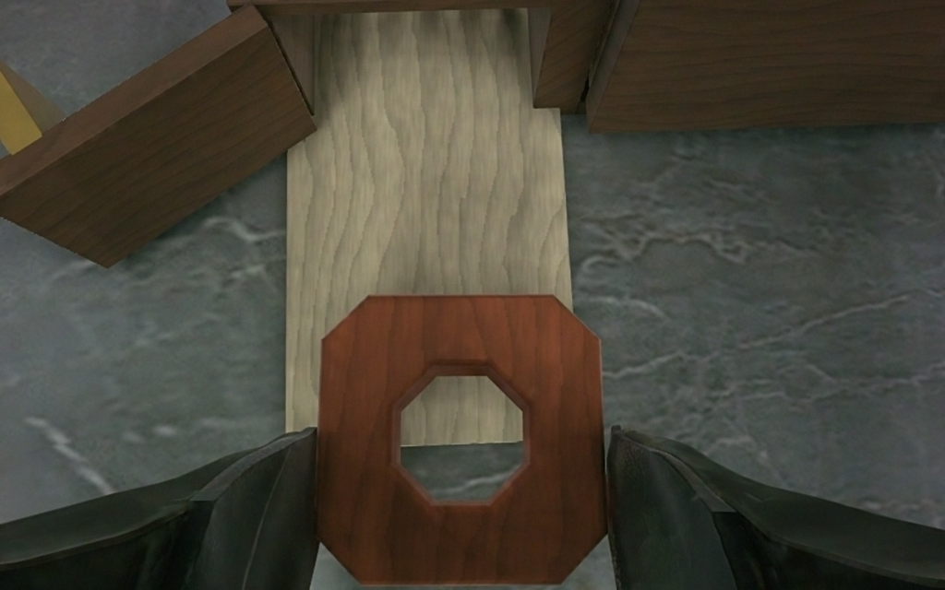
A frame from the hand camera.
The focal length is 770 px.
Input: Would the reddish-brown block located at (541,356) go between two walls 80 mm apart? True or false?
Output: True.
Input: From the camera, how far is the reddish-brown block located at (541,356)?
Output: Maybe 11.4 cm.
